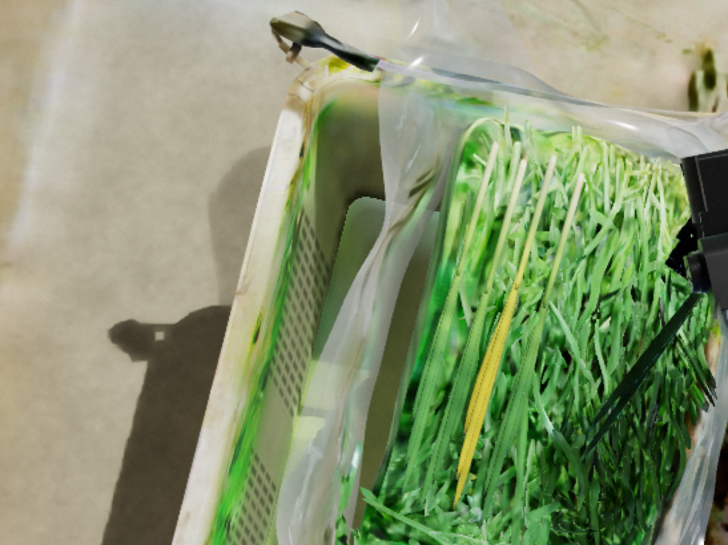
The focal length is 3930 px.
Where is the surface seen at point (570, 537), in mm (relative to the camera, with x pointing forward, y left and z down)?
(3649, -192, 247)

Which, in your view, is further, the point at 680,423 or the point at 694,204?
the point at 680,423

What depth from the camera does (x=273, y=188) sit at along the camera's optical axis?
150.35 inches

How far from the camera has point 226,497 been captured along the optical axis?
12.560 feet

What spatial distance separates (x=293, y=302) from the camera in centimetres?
397.2

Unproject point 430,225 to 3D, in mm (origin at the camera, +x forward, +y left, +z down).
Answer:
(4174, -71, -50)

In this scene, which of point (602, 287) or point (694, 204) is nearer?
point (694, 204)

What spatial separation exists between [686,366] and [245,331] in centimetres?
43.2

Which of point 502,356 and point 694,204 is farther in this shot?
point 502,356

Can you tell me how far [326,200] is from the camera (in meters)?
4.044

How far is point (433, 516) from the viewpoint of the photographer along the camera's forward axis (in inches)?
141.93

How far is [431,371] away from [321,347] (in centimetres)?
54.5

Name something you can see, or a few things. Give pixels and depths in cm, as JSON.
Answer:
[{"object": "green onion stalk", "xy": [491, 362], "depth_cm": 361.1}]

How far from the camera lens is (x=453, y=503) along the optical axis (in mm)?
3618

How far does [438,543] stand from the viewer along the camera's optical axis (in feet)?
11.806

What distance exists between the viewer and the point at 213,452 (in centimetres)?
375.4

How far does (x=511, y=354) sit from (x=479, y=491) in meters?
0.130

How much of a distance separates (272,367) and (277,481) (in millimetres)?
200
